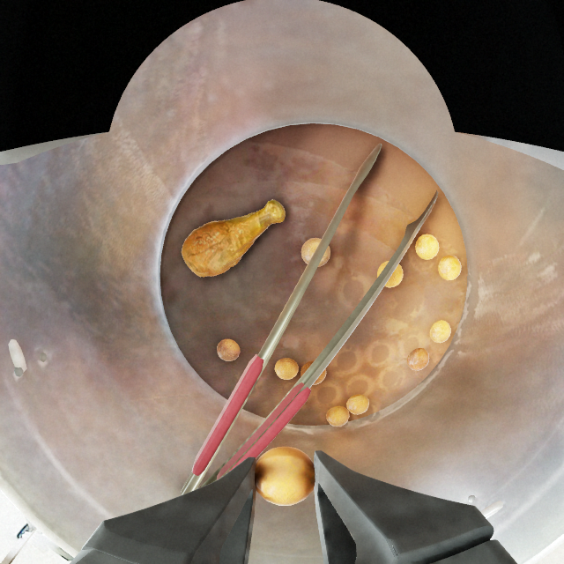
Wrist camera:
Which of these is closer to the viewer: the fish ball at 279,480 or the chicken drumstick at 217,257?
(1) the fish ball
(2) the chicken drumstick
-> 1
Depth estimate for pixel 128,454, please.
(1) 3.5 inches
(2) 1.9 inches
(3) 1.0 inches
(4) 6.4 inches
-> 4
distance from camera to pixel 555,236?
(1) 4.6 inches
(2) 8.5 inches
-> 1
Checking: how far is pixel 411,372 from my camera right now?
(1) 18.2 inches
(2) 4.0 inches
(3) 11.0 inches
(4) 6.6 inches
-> 3
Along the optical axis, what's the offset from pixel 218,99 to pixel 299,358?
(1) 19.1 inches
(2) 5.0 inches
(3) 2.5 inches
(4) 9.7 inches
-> 2
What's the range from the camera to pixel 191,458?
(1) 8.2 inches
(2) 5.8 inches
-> 1
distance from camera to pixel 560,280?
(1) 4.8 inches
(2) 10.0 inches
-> 1
